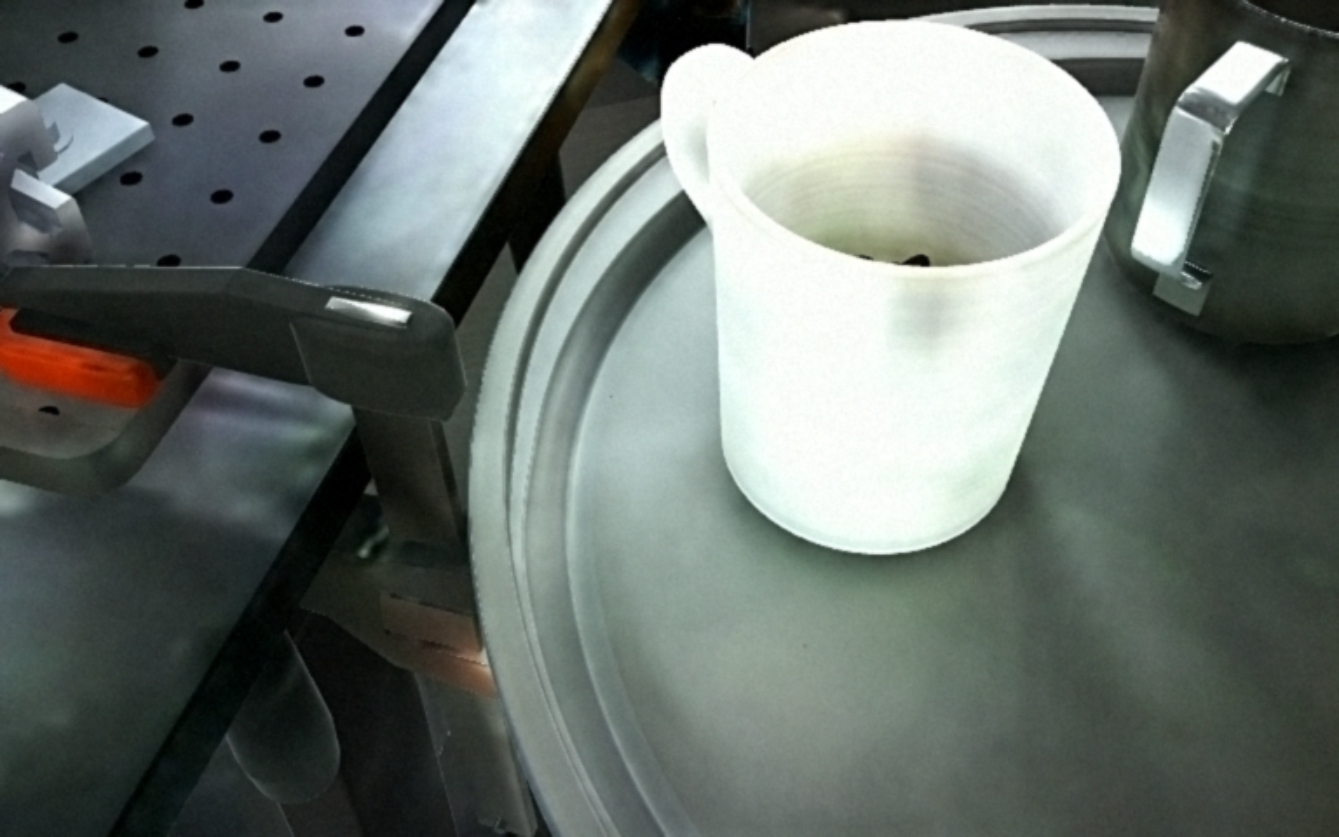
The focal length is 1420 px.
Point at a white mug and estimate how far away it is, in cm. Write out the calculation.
Location: (890, 117)
Opposite edges: (873, 21), (950, 538)
Span in the image = √((950 - 873)² + (538 - 21)²) = 523 px
Real span ≈ 10.4 cm
Depth = focal length · real span / span in the image = 1420 · 10.4 / 523 = 28.2 cm
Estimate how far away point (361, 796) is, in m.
0.71
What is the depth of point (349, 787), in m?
0.69
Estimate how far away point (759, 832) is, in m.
0.25
